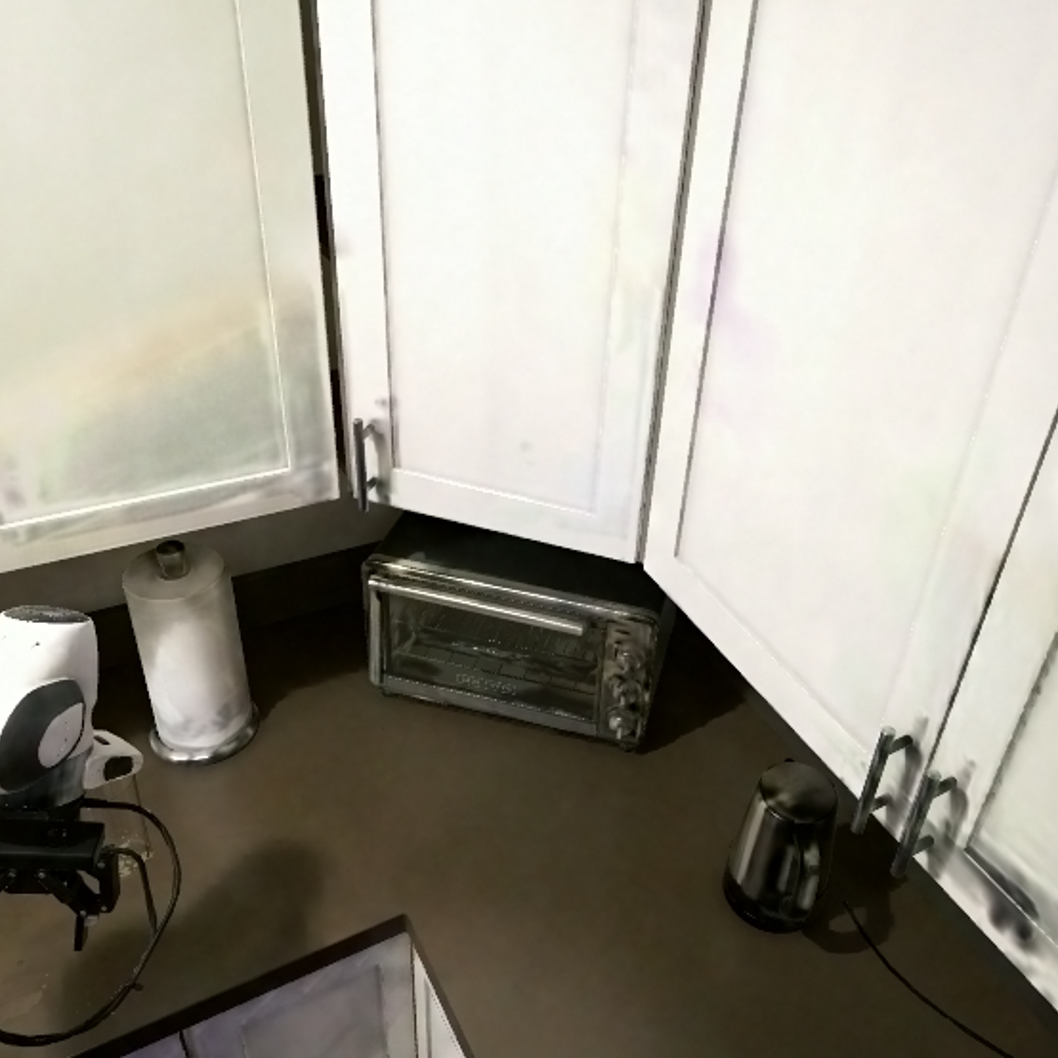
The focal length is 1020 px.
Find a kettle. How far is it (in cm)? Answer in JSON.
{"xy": [776, 824], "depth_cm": 126.1}
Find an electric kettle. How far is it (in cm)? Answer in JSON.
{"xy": [736, 900], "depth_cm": 135.2}
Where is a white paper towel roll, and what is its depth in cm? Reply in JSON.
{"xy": [191, 657], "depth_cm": 137.8}
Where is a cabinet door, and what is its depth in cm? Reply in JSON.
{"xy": [822, 486], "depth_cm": 92.7}
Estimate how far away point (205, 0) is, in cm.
94.6
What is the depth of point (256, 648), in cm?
168.6
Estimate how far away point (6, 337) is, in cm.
100.5
